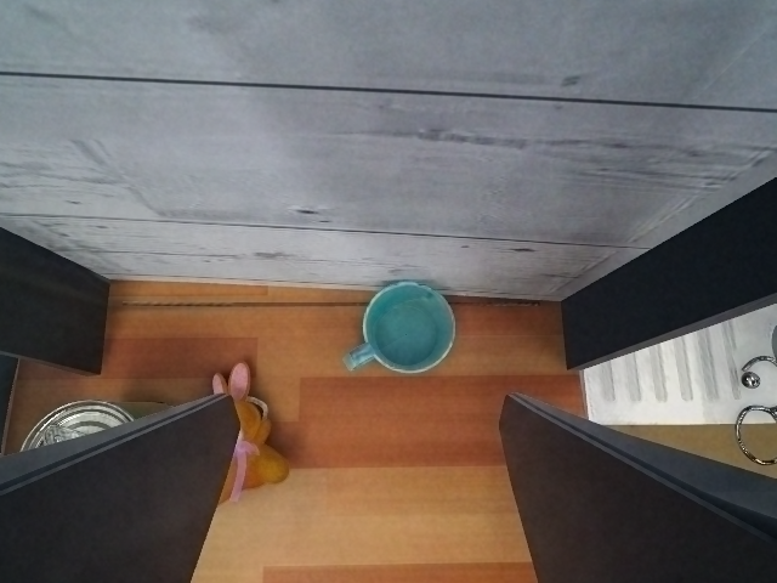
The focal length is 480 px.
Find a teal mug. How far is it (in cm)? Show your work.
Location: (424, 318)
Opposite edges: (363, 325), (455, 329)
Size in the image = sqrt((455 - 363)^2 + (329 - 325)^2) = 92 px
True size ≈ 5.9 cm
Depth = focal length * true size / size in the image = 480 * 5.9 / 92 = 30.8 cm
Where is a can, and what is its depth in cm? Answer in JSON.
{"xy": [153, 407], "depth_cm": 29.6}
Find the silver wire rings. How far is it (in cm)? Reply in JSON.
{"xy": [741, 443], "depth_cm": 32.5}
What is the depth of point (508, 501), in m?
0.317
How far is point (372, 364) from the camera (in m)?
0.337
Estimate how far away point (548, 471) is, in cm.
7.8
